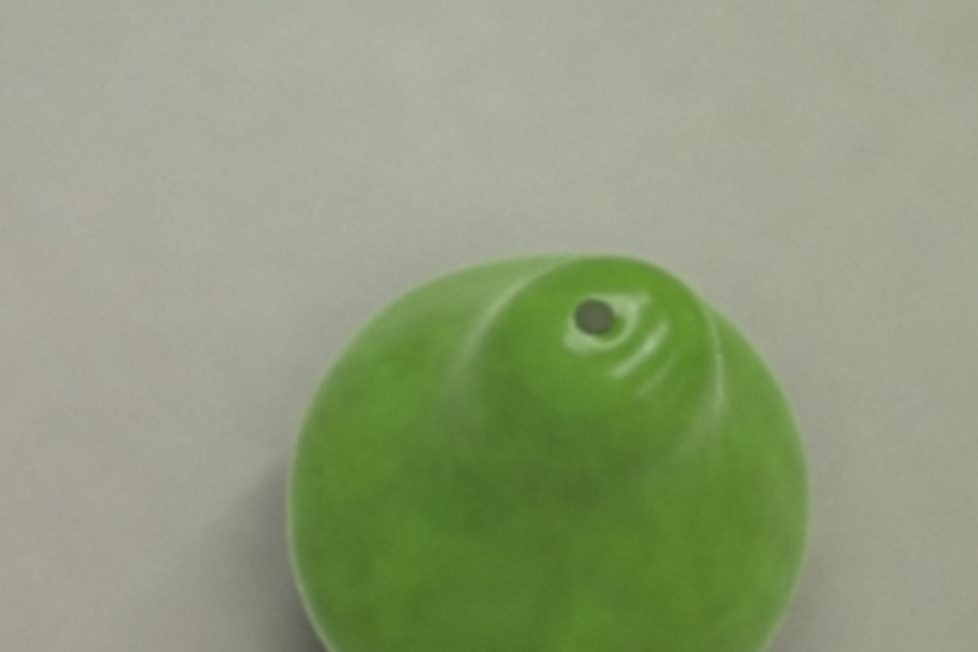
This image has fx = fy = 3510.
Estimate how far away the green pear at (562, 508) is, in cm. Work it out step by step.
Physical size ≈ 7.5 cm
Edge pixels: (287, 508), (810, 508)
Size in the image = 810 - 287 = 523 px
Depth = focal length * physical size / size in the image = 3510 * 7.5 / 523 = 50.3 cm
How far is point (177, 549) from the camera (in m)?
0.55
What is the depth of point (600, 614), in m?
0.48
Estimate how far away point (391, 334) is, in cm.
50.9
